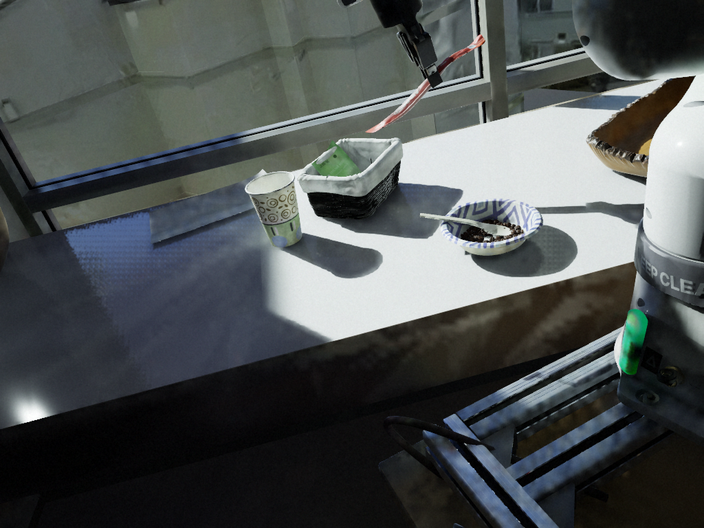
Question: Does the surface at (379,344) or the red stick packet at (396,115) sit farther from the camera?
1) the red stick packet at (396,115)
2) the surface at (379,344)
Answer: 1

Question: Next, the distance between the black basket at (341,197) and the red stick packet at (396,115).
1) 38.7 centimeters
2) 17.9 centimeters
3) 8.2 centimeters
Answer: 2

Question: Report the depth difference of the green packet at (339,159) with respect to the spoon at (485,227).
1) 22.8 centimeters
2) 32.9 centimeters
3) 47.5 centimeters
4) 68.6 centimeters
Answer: 1

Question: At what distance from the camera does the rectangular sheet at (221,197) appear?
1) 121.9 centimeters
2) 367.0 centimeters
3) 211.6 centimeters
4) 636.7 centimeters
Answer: 1

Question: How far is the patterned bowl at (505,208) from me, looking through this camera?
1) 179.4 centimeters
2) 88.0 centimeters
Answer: 2

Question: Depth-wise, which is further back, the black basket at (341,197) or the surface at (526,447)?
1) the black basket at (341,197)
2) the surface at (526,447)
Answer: 1

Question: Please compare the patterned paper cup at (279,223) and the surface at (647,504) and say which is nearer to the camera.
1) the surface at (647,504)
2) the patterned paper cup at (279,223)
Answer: 1

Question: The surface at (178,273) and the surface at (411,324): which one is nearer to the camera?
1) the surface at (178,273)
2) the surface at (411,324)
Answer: 2

